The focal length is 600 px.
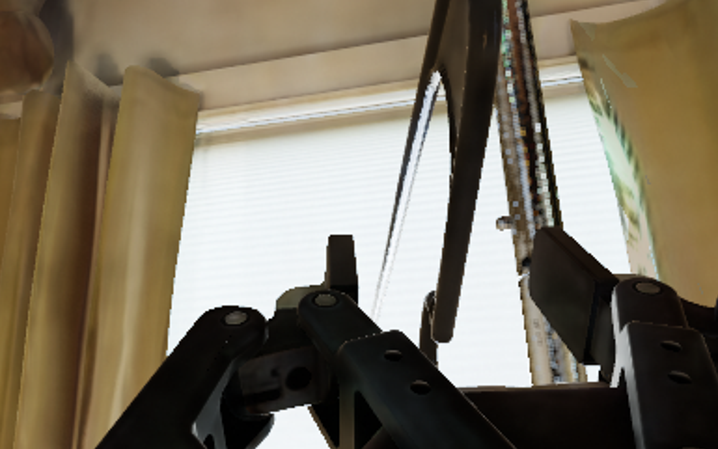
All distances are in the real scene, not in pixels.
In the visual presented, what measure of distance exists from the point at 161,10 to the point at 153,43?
4.25 inches

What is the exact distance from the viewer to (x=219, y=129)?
141.7 centimetres

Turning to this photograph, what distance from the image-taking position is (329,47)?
1.506 m

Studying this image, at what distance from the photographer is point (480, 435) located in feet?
0.260

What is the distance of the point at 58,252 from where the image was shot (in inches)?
43.94

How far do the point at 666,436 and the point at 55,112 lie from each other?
4.976ft

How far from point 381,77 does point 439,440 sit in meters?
1.362

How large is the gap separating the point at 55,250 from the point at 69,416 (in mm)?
315

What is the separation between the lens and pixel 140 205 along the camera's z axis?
118.1 centimetres

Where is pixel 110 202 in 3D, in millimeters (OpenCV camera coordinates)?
(-488, -42, 1144)

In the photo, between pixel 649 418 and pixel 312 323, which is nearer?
pixel 649 418

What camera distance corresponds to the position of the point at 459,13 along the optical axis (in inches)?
5.63

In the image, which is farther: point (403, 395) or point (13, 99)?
point (13, 99)

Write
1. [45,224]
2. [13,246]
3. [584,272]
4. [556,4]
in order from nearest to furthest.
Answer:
1. [584,272]
2. [45,224]
3. [13,246]
4. [556,4]

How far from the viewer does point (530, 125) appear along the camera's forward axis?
31.1 cm

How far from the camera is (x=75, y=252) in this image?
115.9 cm

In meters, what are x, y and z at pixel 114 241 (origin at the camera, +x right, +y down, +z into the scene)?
(-0.469, 0.033, 1.113)
